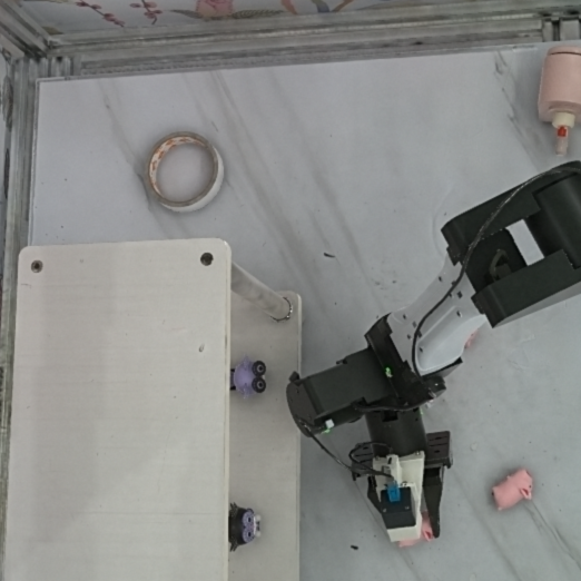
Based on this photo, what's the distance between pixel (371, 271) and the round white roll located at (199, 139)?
0.25 m
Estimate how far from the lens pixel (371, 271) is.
1.43 m
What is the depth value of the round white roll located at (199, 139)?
1.47 m
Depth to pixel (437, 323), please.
1.09 m
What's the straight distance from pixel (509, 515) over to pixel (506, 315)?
0.43 m
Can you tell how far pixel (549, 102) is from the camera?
1.34 m
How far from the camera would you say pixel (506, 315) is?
0.99 m
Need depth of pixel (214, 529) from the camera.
1.06 m
